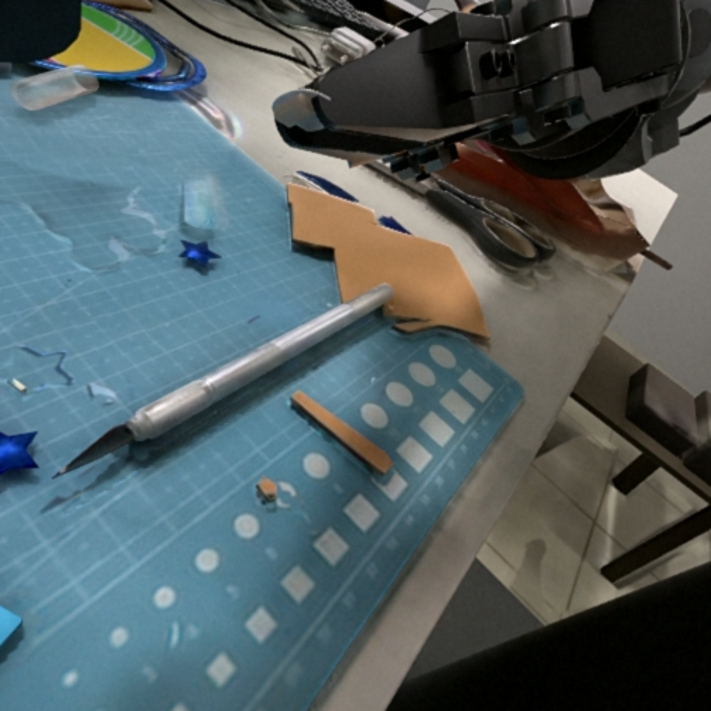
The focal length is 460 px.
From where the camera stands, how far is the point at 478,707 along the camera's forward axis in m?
0.380

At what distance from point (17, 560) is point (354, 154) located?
0.107 meters

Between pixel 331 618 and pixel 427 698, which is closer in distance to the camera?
pixel 331 618

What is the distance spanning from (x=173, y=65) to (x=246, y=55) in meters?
0.101

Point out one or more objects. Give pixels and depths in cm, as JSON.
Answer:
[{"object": "black handled scissors", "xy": [516, 241], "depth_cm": 30.4}, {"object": "clear plastic cap", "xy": [38, 95], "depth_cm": 17.8}, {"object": "tan sheet", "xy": [317, 216], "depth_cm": 21.8}, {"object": "silver craft knife", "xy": [171, 404], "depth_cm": 11.0}]

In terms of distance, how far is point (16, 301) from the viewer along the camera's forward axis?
121 mm

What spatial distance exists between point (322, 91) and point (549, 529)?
1346 mm

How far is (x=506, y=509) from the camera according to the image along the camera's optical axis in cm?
119.6

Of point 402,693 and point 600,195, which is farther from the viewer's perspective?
point 402,693

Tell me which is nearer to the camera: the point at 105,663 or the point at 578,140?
the point at 105,663

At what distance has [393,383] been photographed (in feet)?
0.547

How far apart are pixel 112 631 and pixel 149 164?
0.591 ft

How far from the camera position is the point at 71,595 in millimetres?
84

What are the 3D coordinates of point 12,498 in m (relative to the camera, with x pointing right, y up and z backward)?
(-0.070, -0.029, -0.090)

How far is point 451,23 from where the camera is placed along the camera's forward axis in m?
0.089

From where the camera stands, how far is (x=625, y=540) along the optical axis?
4.316 feet

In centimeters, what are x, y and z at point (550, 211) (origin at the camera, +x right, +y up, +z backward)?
(14.7, 10.9, -35.3)

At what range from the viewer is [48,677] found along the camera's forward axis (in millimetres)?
75
